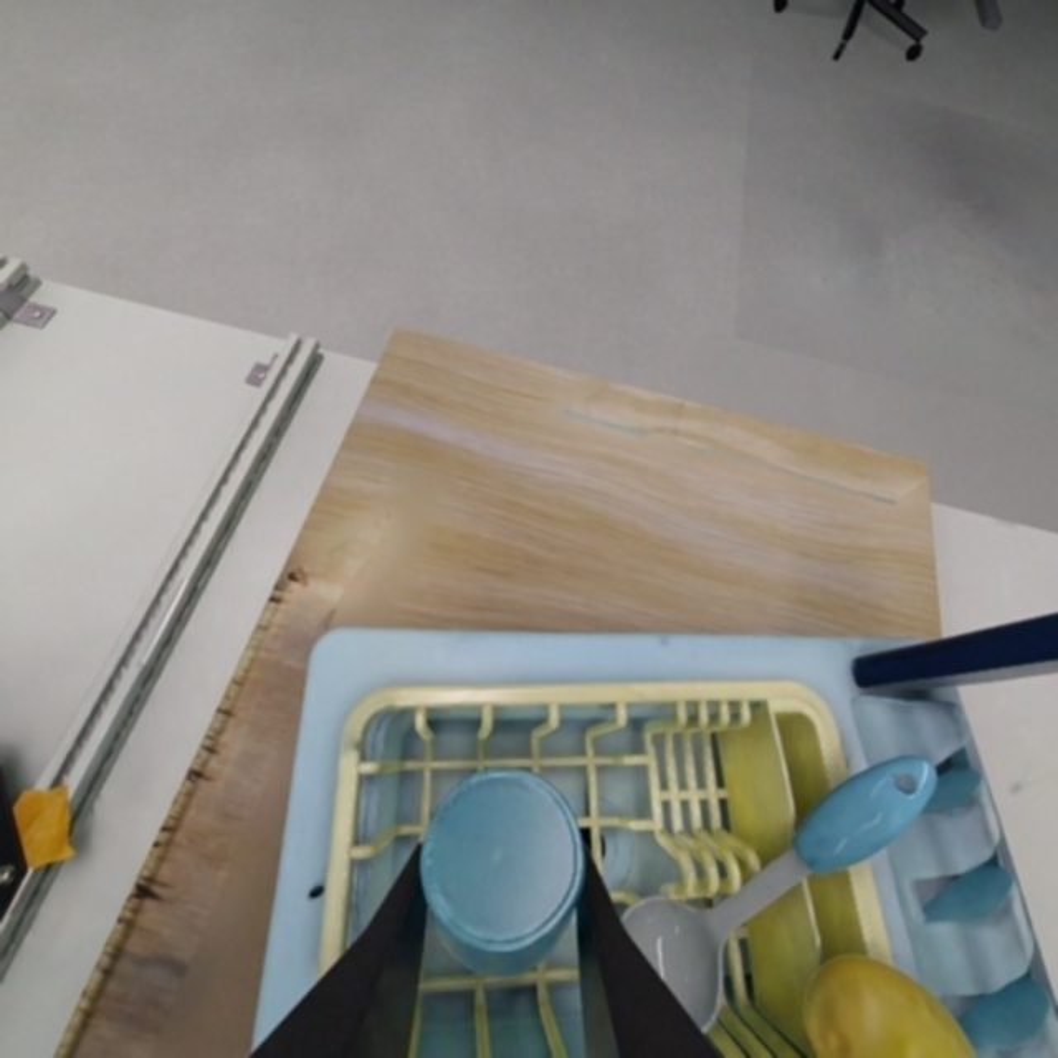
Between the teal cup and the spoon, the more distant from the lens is the spoon.
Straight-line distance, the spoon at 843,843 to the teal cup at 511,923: 13 cm.
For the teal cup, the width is 3 cm.
